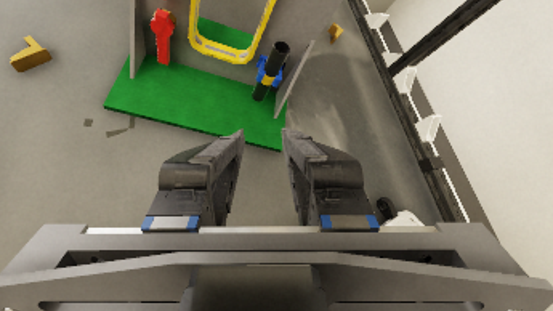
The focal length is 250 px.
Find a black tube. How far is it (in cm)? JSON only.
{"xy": [274, 58], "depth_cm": 24.9}
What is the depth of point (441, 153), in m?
1.44
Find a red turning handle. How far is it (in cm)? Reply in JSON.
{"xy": [159, 26], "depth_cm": 23.9}
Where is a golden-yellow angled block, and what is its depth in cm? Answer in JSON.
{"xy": [40, 55], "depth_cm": 25.5}
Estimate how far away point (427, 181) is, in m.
0.36
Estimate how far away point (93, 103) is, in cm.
26.3
